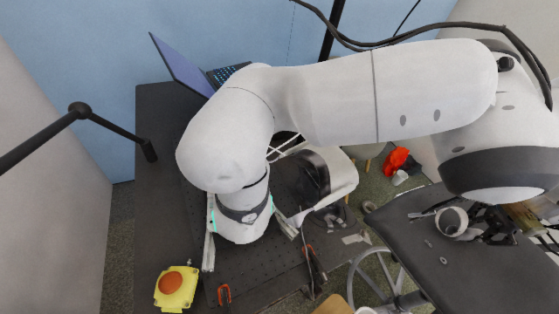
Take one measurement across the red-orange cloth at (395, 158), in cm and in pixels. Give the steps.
True span ≈ 27.1 cm
Opposite edges: (385, 176), (402, 147)
Span in the image = sqrt((402 - 385)^2 + (176 - 147)^2) = 34 px
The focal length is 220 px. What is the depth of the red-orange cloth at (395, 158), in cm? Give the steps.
Depth = focal length * true span / span in the image = 220 * 27.1 / 34 = 175.4 cm
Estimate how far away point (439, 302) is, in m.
0.53
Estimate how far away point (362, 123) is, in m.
0.23
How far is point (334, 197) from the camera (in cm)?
50.3
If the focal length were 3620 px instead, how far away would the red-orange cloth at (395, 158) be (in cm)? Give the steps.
Depth = focal length * true span / span in the image = 3620 * 27.1 / 34 = 2885.4 cm
